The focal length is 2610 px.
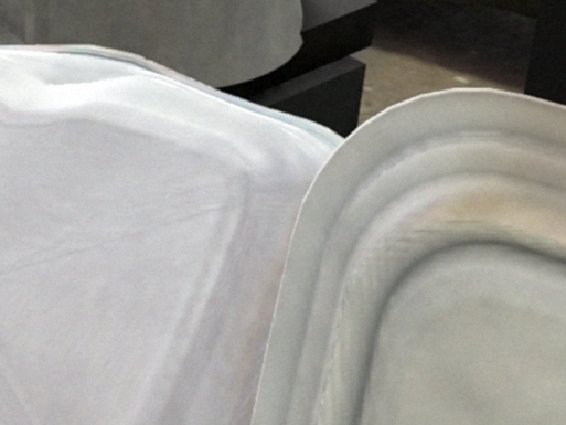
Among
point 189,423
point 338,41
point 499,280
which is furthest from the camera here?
point 338,41

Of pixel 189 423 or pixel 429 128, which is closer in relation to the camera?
pixel 429 128

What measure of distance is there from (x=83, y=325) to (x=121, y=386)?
0.85 inches

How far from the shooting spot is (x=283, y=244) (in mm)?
680

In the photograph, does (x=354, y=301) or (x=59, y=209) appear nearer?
(x=354, y=301)

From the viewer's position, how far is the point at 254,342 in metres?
0.670

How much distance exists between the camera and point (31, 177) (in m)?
0.689

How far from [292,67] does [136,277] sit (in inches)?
16.16

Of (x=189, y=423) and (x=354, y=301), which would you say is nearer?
(x=354, y=301)

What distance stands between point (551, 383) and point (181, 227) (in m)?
0.152

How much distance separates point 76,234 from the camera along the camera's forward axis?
2.235 ft

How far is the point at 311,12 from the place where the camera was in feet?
3.561

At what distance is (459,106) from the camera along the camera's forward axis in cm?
57.2

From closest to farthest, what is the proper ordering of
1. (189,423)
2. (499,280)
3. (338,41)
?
(499,280) < (189,423) < (338,41)

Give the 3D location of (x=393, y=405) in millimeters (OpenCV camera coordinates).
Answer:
(24, 42, 568)

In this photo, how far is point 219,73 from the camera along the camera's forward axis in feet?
3.364

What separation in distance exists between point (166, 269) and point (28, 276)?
1.45 inches

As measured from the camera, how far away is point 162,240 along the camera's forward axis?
0.676 metres

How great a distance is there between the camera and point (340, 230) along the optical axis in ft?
1.911

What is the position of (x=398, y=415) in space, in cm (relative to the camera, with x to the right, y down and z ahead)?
(2.5, 4.4, 56.8)

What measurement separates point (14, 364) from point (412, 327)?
142 millimetres

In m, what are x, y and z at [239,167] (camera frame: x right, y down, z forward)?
(-0.011, -0.012, 0.680)
